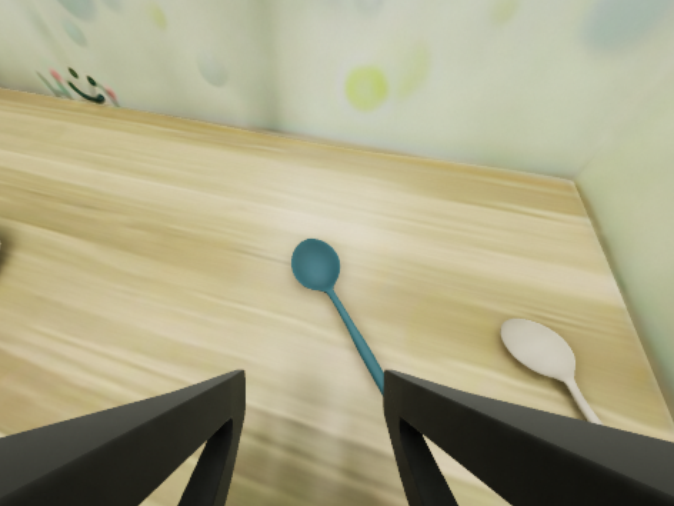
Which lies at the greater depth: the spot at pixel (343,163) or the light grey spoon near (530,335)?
the spot at pixel (343,163)
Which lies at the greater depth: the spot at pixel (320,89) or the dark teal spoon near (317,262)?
the spot at pixel (320,89)
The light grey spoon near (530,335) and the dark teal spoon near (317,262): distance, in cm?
approx. 16.0 centimeters
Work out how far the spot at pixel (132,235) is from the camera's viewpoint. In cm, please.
approx. 23.6 centimeters
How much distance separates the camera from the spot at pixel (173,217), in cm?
approx. 25.1 centimeters
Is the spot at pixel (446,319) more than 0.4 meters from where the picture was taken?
no
